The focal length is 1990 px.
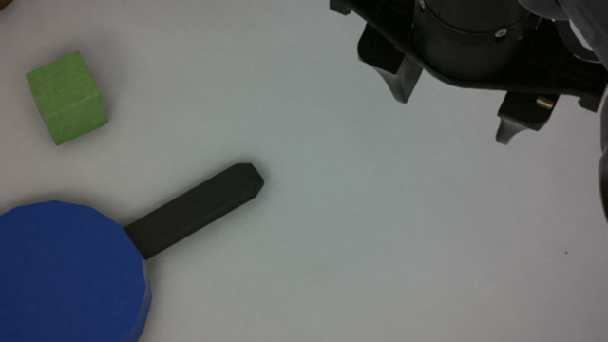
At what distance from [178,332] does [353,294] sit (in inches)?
3.95

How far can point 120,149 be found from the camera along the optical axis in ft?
3.827

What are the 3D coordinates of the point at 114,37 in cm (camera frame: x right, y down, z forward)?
(-11.5, -8.1, 120.4)

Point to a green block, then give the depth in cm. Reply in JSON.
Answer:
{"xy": [80, 104], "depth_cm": 114.4}

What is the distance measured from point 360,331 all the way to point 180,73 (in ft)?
0.658

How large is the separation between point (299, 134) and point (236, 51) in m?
0.070

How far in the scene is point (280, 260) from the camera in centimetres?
112.6

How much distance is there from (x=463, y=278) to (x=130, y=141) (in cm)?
21.4

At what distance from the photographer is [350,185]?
3.760 feet

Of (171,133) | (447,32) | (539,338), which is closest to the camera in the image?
(447,32)

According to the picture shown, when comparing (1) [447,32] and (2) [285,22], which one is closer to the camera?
(1) [447,32]

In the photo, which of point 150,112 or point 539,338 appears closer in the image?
point 539,338

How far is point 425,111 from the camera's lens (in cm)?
116.7

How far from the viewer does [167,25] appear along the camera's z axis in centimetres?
120.6

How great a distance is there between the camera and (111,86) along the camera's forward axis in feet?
3.896

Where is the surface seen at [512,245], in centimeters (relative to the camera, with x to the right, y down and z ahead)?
(11.8, 4.2, 112.2)

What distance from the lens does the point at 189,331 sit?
43.63 inches

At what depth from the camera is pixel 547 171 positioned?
3.750 ft
